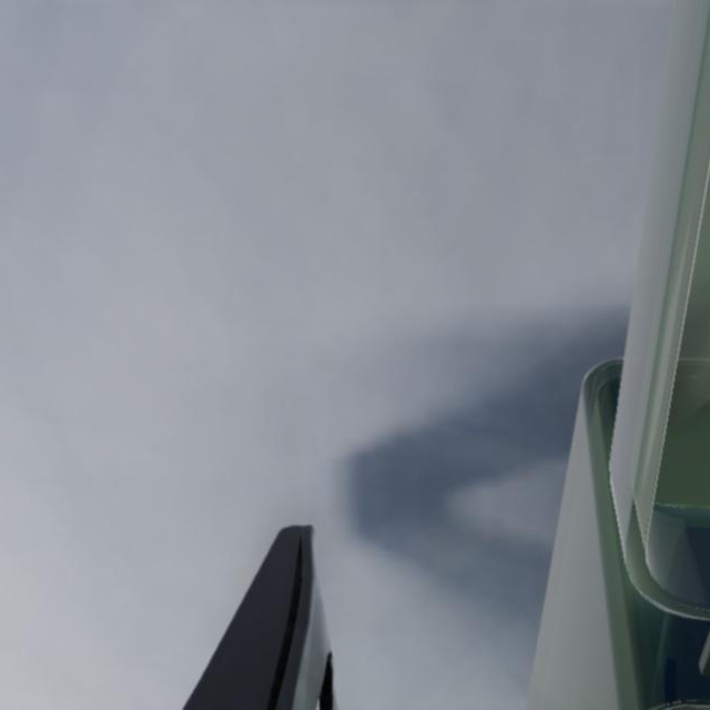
Is pixel (x=306, y=54) located on the left relative to the gripper in this image?
Yep

